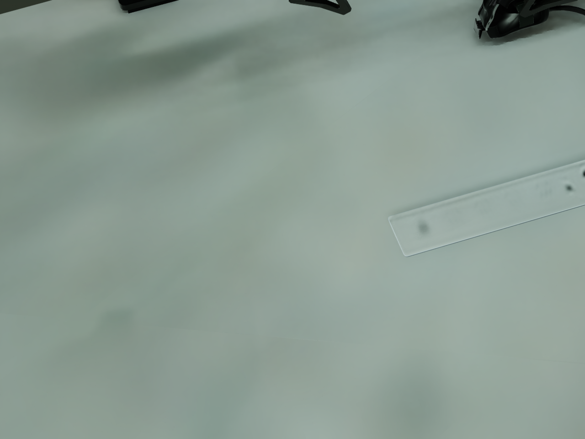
how far away is the long flat strip located at (457,213) from the camera in this shot
[centimeters]
Answer: 279 centimetres
Less than 140 centimetres from the camera: is that where the spot at pixel (276,10) is?
Answer: no
Where along the depth axis is the spot at pixel (432,257), counting from the camera, in centimeters?
Answer: 274 centimetres
what depth is the spot at pixel (308,135) at
[centimeters]
Answer: 290 centimetres
